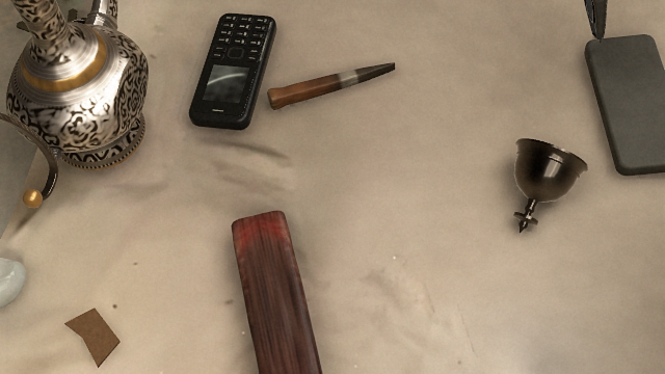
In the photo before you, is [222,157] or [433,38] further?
[433,38]

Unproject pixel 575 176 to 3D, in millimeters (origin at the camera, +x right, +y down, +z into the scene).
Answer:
(169, -8, 662)

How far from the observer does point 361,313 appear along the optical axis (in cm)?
65.0

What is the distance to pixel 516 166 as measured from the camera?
67.1 centimetres

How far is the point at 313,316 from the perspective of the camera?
652 millimetres

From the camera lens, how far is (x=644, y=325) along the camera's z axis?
0.628 meters

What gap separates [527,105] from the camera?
28.95 inches

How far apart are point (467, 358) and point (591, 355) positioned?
0.081 metres

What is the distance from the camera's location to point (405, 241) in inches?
26.70

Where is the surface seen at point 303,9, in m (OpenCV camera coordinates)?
(-0.024, -0.151, 0.811)

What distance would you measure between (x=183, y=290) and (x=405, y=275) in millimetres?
157

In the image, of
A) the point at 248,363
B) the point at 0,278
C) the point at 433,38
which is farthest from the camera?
the point at 433,38

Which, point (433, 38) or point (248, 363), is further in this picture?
point (433, 38)

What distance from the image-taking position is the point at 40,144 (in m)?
0.650

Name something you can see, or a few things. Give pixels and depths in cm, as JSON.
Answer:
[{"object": "ornate silver ewer", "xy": [95, 84], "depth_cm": 66.6}, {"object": "dark metallic cup", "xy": [548, 167], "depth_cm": 65.3}, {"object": "reddish-brown wooden block", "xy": [280, 340], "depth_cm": 61.1}, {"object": "brown handled chisel", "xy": [316, 86], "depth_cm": 74.7}, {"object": "black mobile phone", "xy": [229, 52], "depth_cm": 77.1}]

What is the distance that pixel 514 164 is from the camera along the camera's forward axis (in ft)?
2.223

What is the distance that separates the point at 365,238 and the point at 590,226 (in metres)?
0.159

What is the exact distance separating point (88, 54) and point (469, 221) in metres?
0.293
